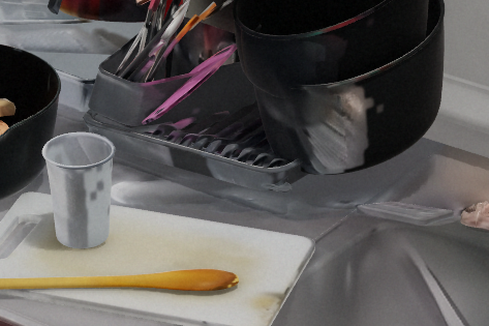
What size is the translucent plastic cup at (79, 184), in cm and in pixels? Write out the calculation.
Real size ≈ 11.0 cm
Edges: (79, 132), (79, 248)
Apparent size = 248 − 132 = 116 px
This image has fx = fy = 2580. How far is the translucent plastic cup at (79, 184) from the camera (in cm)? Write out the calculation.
Depth = focal length × real size ÷ apparent size = 2580 × 11.0 ÷ 116 = 244.7 cm
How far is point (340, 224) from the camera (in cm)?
252.4
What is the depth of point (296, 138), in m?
2.533
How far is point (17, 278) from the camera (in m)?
2.378
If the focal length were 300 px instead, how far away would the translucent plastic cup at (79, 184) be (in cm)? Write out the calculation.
Depth = focal length × real size ÷ apparent size = 300 × 11.0 ÷ 116 = 28.4 cm
